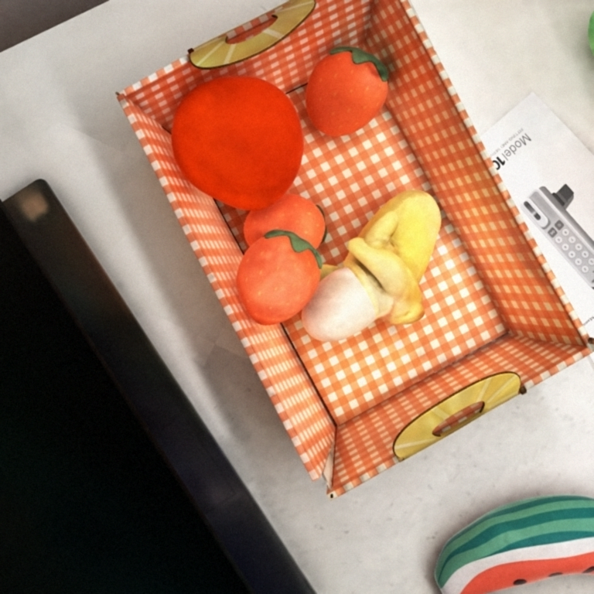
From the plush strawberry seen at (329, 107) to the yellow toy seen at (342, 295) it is 12.2 centimetres.
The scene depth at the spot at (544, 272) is 65.3 centimetres.
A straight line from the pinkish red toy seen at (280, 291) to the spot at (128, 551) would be 17.4 centimetres long.
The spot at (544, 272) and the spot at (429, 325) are 11.1 centimetres apart.
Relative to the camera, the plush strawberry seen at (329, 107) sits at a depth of 70.7 centimetres.
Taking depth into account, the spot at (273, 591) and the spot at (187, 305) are 19.4 centimetres apart.
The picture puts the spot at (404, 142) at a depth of 75.3 centimetres.
